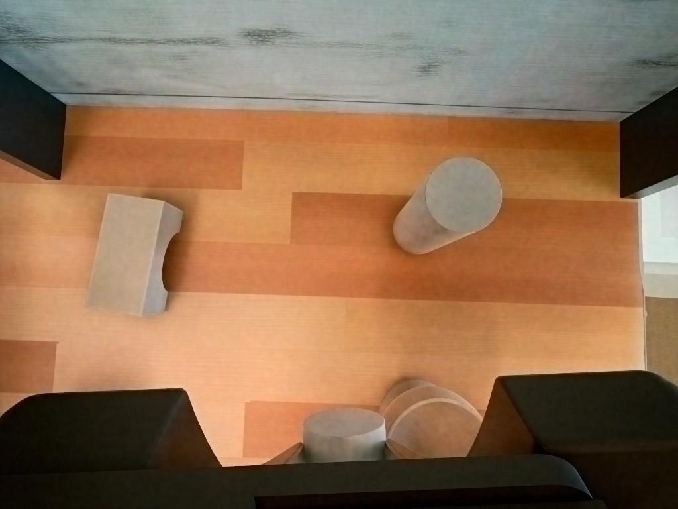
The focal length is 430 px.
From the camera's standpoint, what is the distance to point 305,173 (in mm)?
250

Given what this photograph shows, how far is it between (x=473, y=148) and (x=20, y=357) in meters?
0.28

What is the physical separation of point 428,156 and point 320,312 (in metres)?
0.11

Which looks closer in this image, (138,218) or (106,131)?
(138,218)

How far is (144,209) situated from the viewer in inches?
8.58

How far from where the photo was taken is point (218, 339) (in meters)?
0.24

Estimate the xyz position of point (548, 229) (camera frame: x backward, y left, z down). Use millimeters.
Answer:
(-248, -121, -14)

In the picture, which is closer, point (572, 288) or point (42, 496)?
point (42, 496)

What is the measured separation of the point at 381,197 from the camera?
0.817 ft

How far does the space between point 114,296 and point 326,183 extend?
0.417 feet

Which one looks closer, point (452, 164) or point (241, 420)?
point (452, 164)

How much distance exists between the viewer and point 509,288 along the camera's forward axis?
0.24m

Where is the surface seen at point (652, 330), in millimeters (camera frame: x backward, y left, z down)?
(-334, -244, 59)

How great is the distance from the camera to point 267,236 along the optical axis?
0.809ft

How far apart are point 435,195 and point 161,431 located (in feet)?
0.43

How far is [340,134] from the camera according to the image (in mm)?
252

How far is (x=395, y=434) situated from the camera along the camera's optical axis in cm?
20.6
